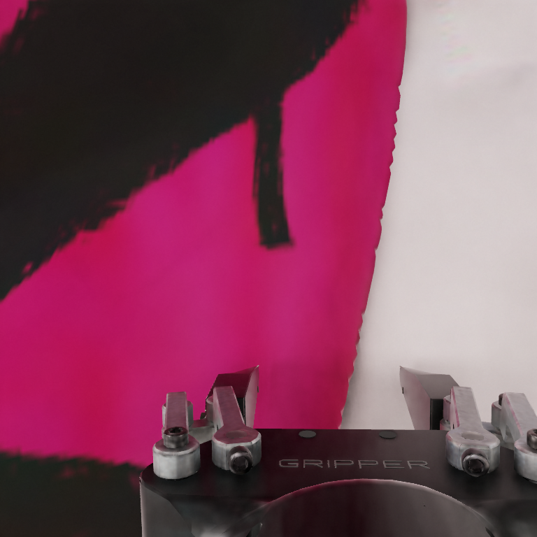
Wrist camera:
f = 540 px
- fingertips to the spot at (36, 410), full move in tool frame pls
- left: 13.3 centimetres, then down: 2.2 centimetres, then forward: 0.5 centimetres
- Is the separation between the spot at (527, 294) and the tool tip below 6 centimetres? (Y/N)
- N
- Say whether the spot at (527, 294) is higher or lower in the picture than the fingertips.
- higher
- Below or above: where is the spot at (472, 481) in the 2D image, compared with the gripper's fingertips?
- below
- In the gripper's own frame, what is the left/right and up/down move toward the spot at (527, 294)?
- right: 9.9 centimetres, then up: 2.8 centimetres
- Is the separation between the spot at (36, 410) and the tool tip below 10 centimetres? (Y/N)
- N
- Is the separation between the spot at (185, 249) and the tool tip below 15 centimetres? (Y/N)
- Y
